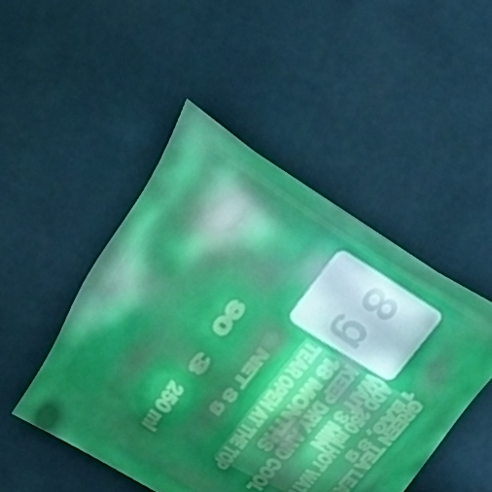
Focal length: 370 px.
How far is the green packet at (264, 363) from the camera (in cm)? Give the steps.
True size ≈ 9.7 cm
Edges: (99, 255), (421, 466)
Apparent size = √((421 − 99)² + (466 − 255)²) = 385 px
Distance from the camera = focal length × true size / apparent size = 370 × 9.7 / 385 = 9.3 cm
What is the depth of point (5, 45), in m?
0.085
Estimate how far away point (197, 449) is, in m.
0.091
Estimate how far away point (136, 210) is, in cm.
8.5
